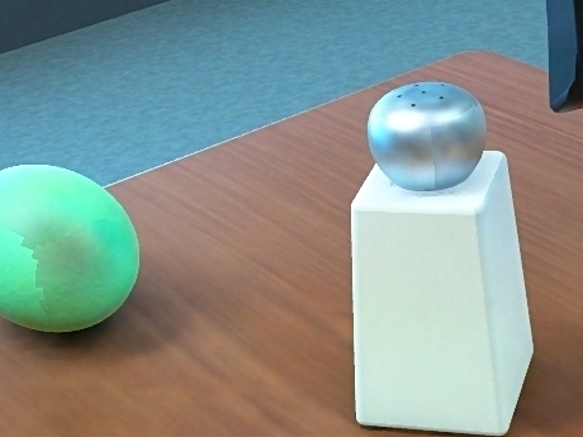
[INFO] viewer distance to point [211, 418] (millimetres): 350
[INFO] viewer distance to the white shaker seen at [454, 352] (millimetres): 322
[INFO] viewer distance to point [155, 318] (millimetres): 395
